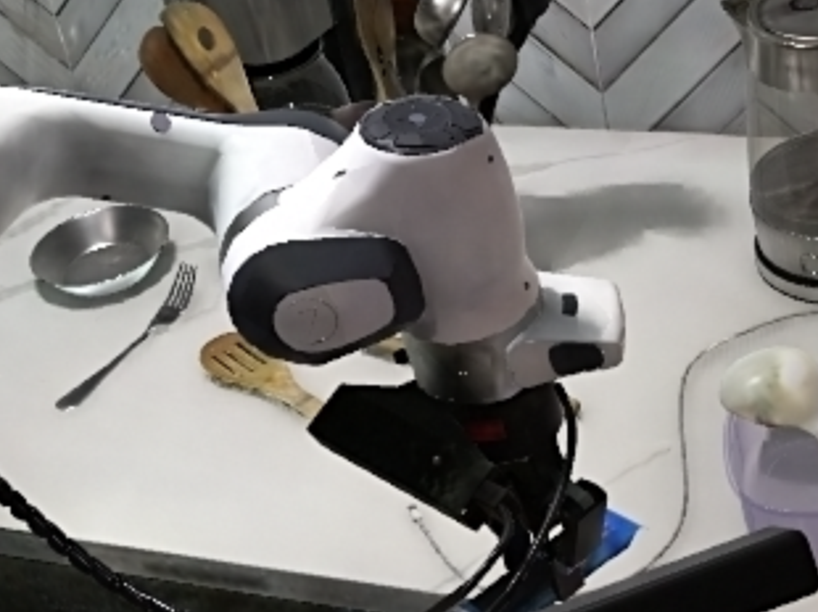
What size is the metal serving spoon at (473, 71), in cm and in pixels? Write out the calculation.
True span ≈ 6.2 cm
Opposite edges: (453, 92), (506, 39)
Apparent span = √((506 − 453)² + (92 − 39)²) = 75 px
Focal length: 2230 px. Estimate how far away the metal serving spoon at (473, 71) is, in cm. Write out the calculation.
Depth = focal length × true span ÷ apparent span = 2230 × 6.2 ÷ 75 = 184.3 cm
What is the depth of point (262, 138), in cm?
134.1
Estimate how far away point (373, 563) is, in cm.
166.2
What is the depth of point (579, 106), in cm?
212.2
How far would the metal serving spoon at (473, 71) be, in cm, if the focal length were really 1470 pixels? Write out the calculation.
Depth = focal length × true span ÷ apparent span = 1470 × 6.2 ÷ 75 = 121.5 cm
